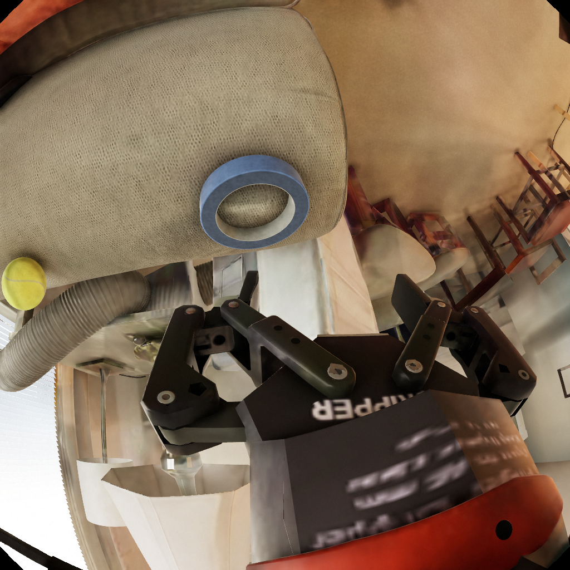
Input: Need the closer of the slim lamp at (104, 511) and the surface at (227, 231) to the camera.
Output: surface at (227, 231)
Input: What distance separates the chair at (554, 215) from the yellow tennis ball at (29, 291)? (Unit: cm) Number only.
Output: 198.4
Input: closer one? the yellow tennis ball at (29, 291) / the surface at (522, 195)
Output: yellow tennis ball at (29, 291)
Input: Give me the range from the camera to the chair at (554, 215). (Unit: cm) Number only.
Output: 91.3
